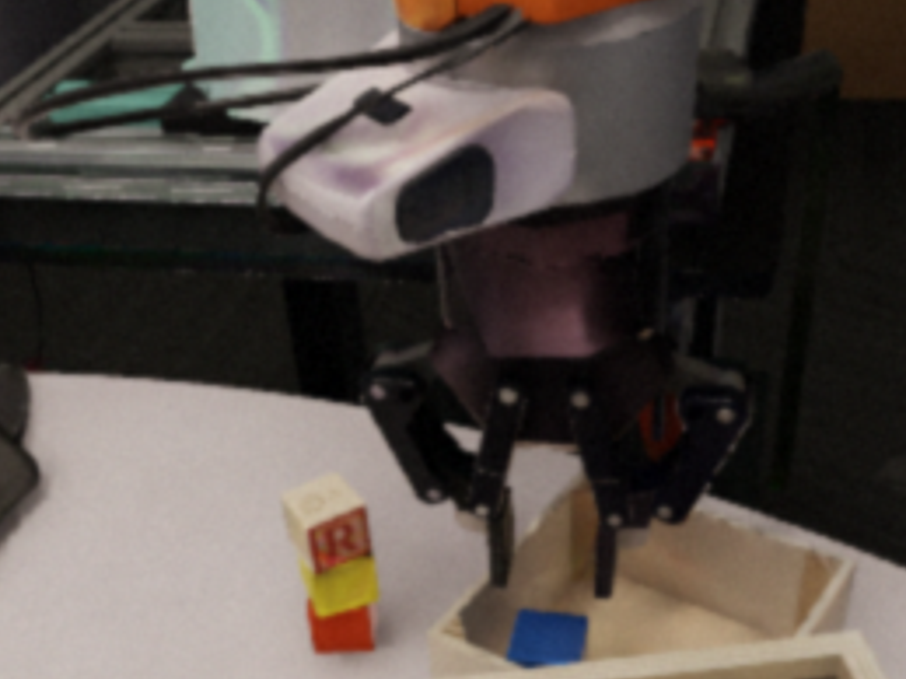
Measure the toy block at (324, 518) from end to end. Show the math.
Actual span ≈ 3.9 cm
Opposite edges: (310, 483), (343, 563)
Span in the image = sqrt((343 - 310)^2 + (563 - 483)^2) = 87 px
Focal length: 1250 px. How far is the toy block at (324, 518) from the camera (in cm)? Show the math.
Distance from the camera = focal length * actual span / span in the image = 1250 * 3.9 / 87 = 56.0 cm
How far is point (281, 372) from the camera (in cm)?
221.7
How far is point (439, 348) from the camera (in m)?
0.43
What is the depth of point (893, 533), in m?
1.73
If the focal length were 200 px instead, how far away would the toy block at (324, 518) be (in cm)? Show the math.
Distance from the camera = focal length * actual span / span in the image = 200 * 3.9 / 87 = 9.0 cm
